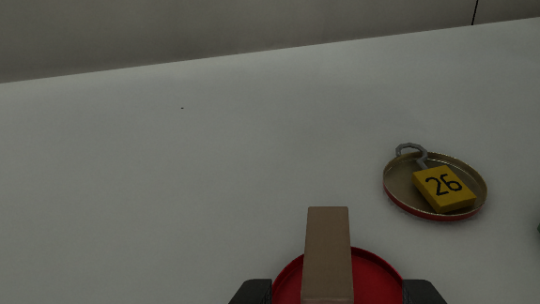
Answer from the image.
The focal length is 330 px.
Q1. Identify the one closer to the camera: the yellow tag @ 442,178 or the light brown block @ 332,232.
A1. The light brown block

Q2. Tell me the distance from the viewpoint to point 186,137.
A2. 29.2 centimeters

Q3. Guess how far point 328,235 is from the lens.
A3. 13.0 centimeters

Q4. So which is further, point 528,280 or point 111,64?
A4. Point 111,64

